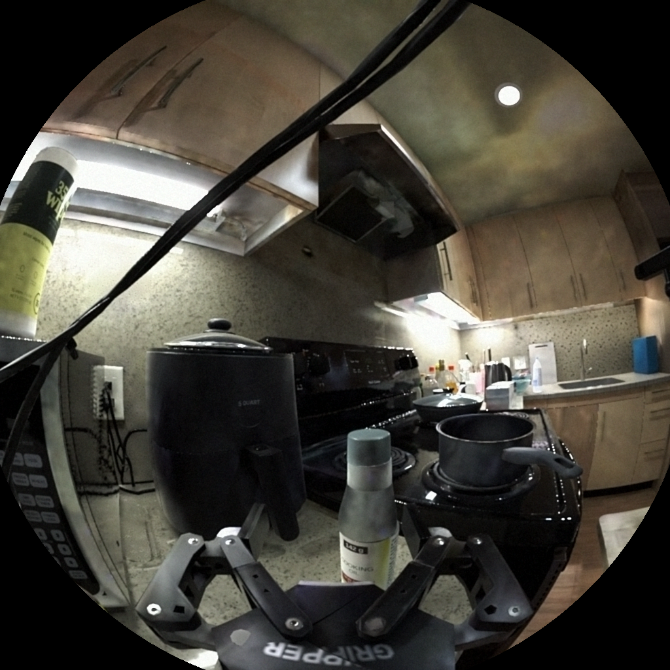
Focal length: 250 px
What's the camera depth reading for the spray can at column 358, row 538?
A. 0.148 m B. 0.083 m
A.
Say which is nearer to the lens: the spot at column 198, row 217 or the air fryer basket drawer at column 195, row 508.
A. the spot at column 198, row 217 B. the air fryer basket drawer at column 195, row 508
A.
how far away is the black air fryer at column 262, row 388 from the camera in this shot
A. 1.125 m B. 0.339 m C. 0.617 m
B.
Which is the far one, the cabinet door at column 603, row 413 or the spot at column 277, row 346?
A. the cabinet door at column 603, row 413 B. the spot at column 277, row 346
A.
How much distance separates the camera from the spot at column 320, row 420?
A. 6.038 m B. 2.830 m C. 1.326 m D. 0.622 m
D.
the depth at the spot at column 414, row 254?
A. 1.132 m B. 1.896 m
A.
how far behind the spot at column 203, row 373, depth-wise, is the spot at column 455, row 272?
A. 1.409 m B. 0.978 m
B.
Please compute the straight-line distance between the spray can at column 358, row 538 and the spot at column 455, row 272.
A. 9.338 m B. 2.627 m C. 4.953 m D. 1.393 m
D.
